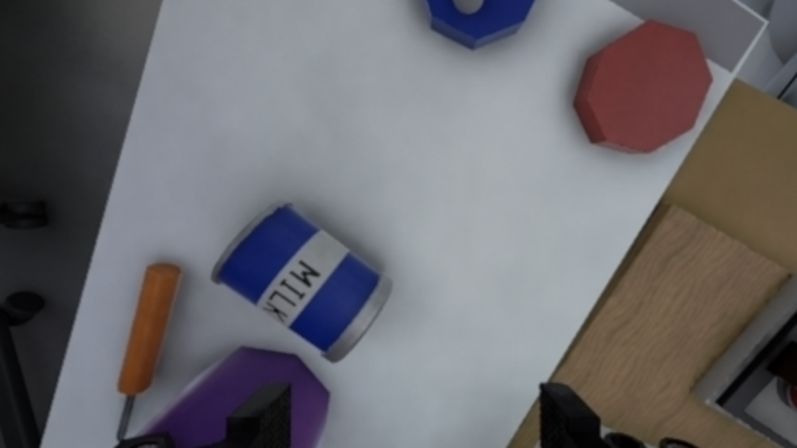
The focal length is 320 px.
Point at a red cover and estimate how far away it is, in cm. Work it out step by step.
Pixel: (640, 98)
Opposite edges: (615, 40), (672, 139)
Apparent size = √((672 - 615)² + (139 - 40)²) = 114 px
Physical size ≈ 5.9 cm
Depth = focal length · physical size / apparent size = 320 · 5.9 / 114 = 16.6 cm
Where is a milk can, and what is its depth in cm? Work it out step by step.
Pixel: (298, 260)
Opposite edges: (239, 232), (368, 329)
Apparent size = √((368 - 239)² + (329 - 232)²) = 161 px
Physical size ≈ 7.2 cm
Depth = focal length · physical size / apparent size = 320 · 7.2 / 161 = 14.3 cm
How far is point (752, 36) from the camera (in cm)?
17.3
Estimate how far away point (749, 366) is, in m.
0.227
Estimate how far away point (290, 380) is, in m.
0.190
